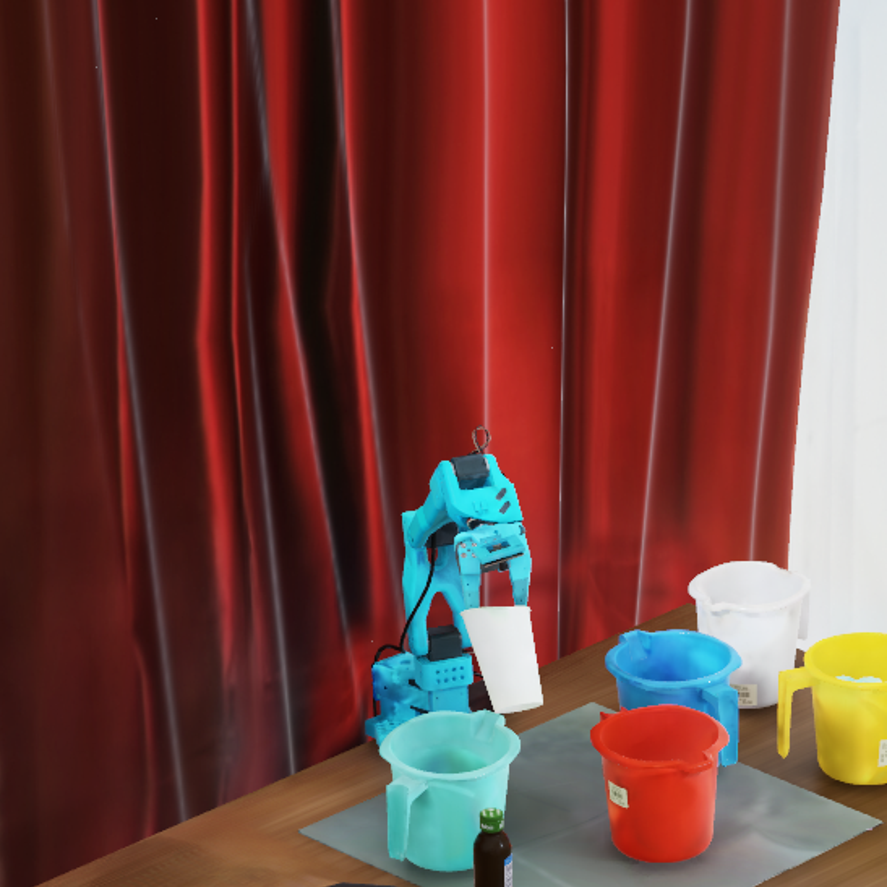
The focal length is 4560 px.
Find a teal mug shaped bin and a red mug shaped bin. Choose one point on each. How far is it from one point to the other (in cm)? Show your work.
Teal mug shaped bin: at (435, 816), depth ≈ 427.0 cm
Red mug shaped bin: at (654, 790), depth ≈ 427.4 cm
Difference in the image plane ≈ 20.6 cm
Depth difference = 427.4 - 427.0 = 0.4 cm
Total distance = √(difference in the image plane² + depth difference²) = √(20.6² + 0.4²) = 20.6 cm
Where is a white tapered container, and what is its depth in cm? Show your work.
Position in the image: (503, 668)
Edge pixels: (494, 606), (509, 711)
Size in the image = √((509 - 494)² + (711 - 606)²) = 106 px
Real size ≈ 10.0 cm
Distance = focal length × real size / size in the image = 4560 × 10.0 / 106 = 430.2 cm
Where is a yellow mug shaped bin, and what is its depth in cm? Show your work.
Position in the image: (855, 720)
Edge pixels: (849, 783), (853, 632)
Size in the image = √((853 - 849)² + (783 - 632)²) = 151 px
Real size ≈ 15.4 cm
Distance = focal length × real size / size in the image = 4560 × 15.4 / 151 = 465.1 cm
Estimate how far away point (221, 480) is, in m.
4.688
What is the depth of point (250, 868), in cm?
433.2
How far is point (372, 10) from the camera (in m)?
4.661
